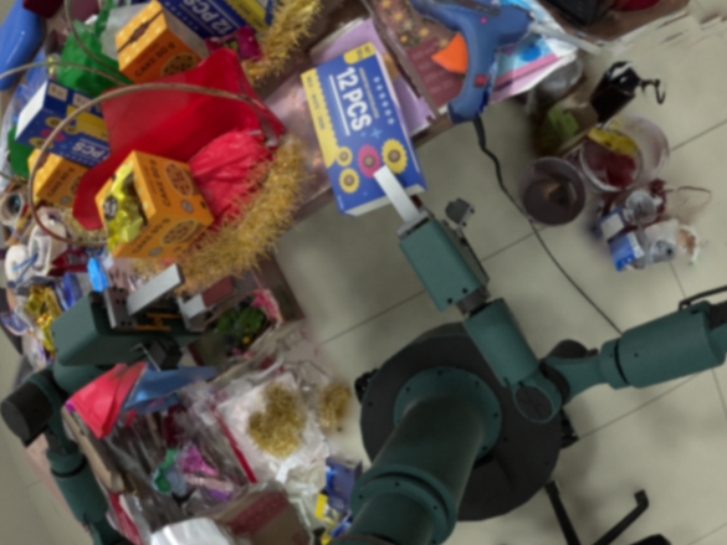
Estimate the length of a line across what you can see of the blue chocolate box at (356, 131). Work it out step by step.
True size ≈ 9.8 cm
Edges: (319, 144), (402, 115)
Size in the image = √((402 − 319)² + (144 − 115)²) = 88 px
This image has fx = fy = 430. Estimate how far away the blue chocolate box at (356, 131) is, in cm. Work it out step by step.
Distance = focal length × true size ÷ size in the image = 430 × 9.8 ÷ 88 = 47.9 cm
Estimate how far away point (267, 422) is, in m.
1.228
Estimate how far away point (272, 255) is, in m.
1.342
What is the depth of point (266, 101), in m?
0.527
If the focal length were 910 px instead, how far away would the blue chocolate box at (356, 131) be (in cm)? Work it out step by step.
Distance = focal length × true size ÷ size in the image = 910 × 9.8 ÷ 88 = 101.3 cm
